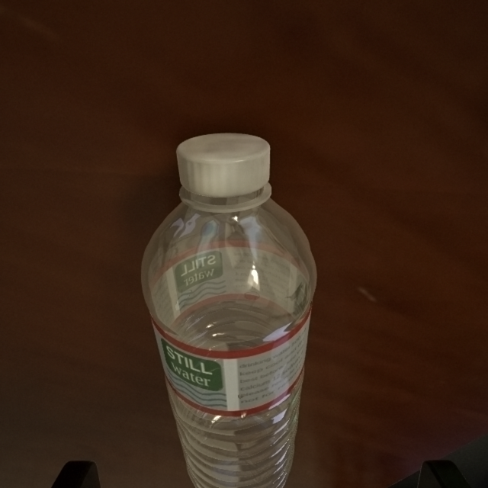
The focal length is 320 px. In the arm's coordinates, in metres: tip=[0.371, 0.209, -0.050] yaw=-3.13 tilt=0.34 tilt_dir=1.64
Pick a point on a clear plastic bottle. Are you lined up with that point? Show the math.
Clear plastic bottle: pixel (250, 351)
Where the gripper would land: (255, 395)
Offset right in the picture: about -0.002 m
Offset up in the picture: about 0.024 m
Picture right, in the arm's axes = (cos(yaw), sin(yaw)) = (cos(-3.13), sin(-3.13)) = (-1.000, -0.012)
Picture up, in the arm's axes = (-sin(yaw), cos(yaw)) = (0.012, -1.000)
Move = offset right * picture right + offset up * picture up = -0.002 * (-1.000, -0.012) + 0.024 * (0.012, -1.000) = (0.002, -0.024) m
Target = tip + move = (0.371, 0.209) + (0.002, -0.024) = (0.373, 0.185) m
Length of the move = sqrt(0.002^2 + (-0.024)^2) = 0.024 m
Lined up (within 0.02 m)? 0.024 >= 0.02, so no
